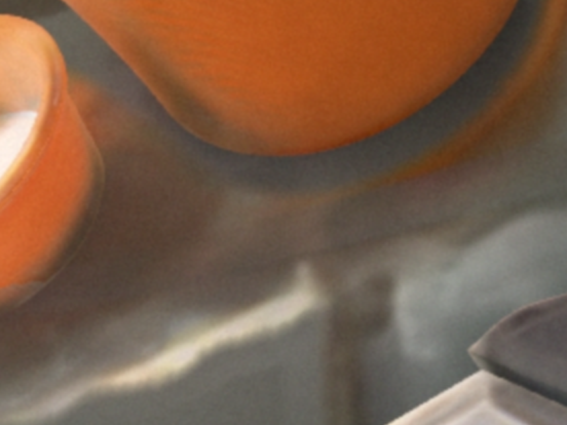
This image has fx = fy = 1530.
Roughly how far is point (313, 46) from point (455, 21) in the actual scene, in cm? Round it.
5cm

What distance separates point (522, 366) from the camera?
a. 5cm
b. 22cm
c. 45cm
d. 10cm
c

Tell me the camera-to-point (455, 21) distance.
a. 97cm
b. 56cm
b

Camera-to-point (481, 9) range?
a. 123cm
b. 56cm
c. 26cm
b

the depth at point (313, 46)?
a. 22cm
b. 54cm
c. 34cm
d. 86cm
b

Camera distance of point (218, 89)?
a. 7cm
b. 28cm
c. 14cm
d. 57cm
d

